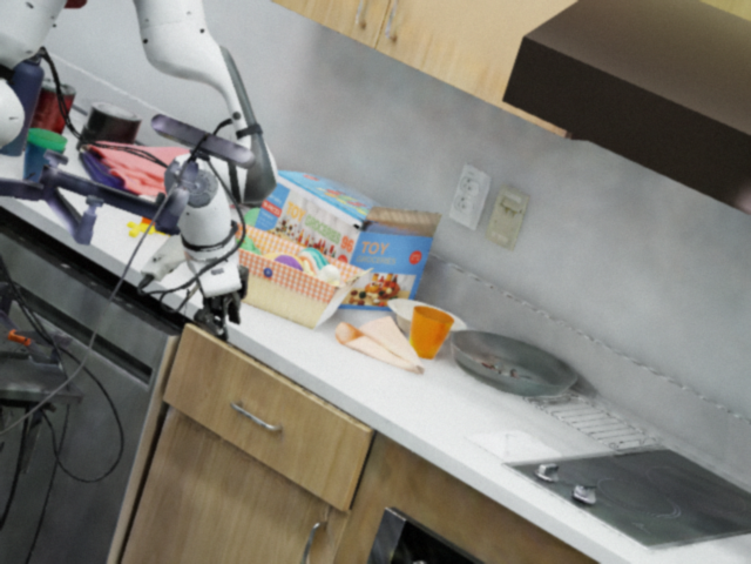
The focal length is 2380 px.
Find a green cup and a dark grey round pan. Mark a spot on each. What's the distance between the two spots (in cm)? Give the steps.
Green cup: at (55, 140), depth ~ 470.8 cm
Dark grey round pan: at (530, 360), depth ~ 450.4 cm
Gap in the image plane ~ 102.1 cm
Depth gap = 470.8 - 450.4 = 20.4 cm
Total distance = sqrt(gap in the image plane**2 + depth gap**2) = sqrt(102.1**2 + 20.4**2) = 104.1 cm
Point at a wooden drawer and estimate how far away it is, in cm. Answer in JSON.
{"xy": [262, 396], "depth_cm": 413.6}
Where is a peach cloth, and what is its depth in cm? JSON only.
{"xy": [384, 341], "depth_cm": 429.8}
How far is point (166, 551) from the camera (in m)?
4.32
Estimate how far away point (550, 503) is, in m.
3.81
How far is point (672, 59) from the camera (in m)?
3.75
